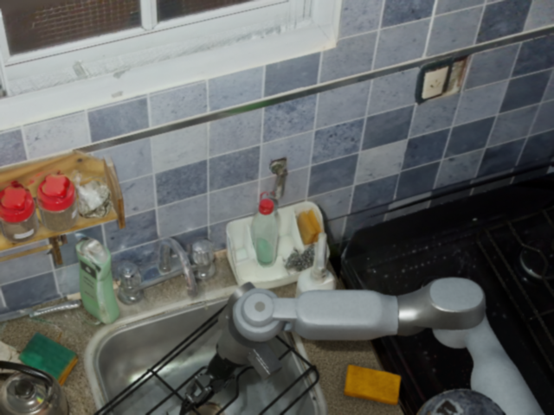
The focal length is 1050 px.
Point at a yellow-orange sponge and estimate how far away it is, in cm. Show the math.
Position in the image: (368, 378)
Edges: (345, 379), (398, 390)
Size in pixels = √((398 - 345)² + (390 - 379)²) = 54 px
Real size ≈ 11.0 cm
Depth = focal length · real size / size in pixels = 1050 · 11.0 / 54 = 213.9 cm
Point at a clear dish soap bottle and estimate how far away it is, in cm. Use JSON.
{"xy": [265, 226], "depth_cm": 216.9}
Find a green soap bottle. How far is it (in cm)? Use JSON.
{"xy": [104, 305], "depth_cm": 211.8}
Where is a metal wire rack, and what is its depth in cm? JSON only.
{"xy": [151, 369], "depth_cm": 210.2}
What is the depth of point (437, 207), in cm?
234.0
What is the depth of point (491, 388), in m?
1.74
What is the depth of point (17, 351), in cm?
211.7
